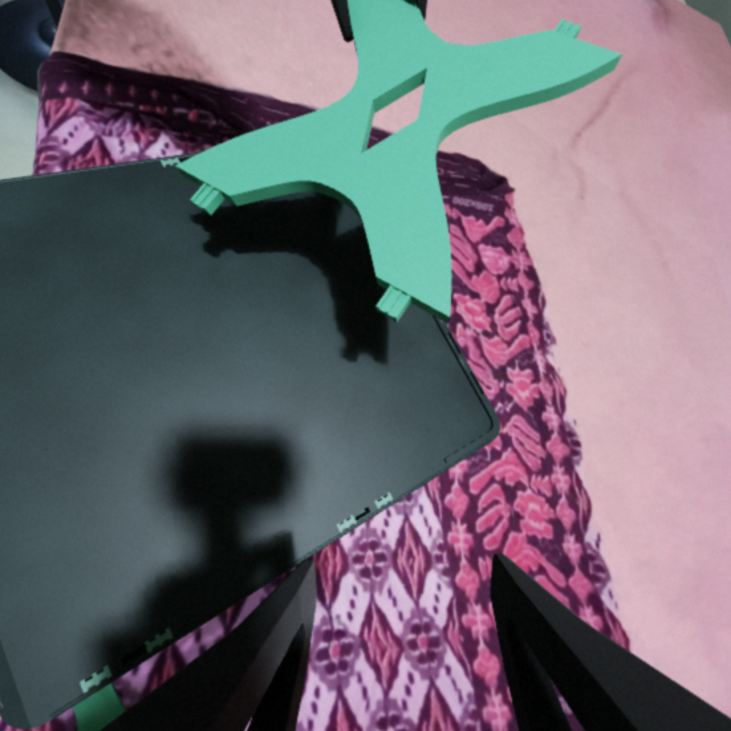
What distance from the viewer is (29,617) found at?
13.1 cm

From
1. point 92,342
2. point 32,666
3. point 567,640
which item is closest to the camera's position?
point 567,640

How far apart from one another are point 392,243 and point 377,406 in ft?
0.273

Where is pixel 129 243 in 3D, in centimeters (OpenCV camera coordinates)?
(-10.8, -5.6, 18.1)

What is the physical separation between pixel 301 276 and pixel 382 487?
0.114 meters

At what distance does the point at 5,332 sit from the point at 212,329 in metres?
0.075

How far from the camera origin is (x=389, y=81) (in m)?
0.155

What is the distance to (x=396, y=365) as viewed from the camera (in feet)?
0.646

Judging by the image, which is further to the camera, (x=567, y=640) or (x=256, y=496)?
(x=256, y=496)

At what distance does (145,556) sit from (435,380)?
0.148m

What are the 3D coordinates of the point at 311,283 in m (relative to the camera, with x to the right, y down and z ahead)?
(-0.028, -0.043, 0.199)

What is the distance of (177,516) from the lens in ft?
0.494

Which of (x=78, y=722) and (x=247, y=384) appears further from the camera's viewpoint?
(x=78, y=722)

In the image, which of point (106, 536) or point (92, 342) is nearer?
point (106, 536)

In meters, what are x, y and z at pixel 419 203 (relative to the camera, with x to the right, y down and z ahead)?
(0.020, -0.058, 0.136)

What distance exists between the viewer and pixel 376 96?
0.503ft

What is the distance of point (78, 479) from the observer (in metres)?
0.147

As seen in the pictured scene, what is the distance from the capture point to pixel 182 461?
0.517 feet

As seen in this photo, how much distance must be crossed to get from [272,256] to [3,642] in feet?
0.587

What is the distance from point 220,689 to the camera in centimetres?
5.5

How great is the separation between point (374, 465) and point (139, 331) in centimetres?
12.1

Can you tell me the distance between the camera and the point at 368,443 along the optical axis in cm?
18.0

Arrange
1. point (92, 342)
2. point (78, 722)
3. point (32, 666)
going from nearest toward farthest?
1. point (32, 666)
2. point (92, 342)
3. point (78, 722)
